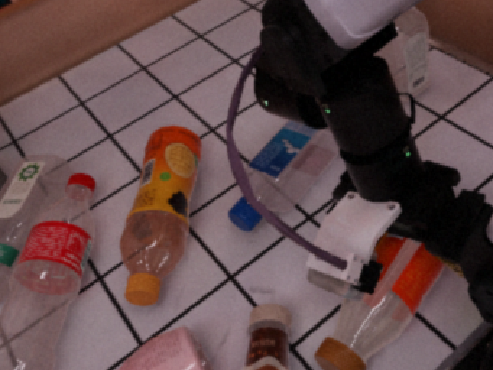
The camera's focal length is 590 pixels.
The distance separating the clear plastic bottle @ (10, 366) and the orange plastic bottle @ (155, 200) is roughly 7 in.
The estimated width of the orange plastic bottle @ (155, 200) is 2 in.
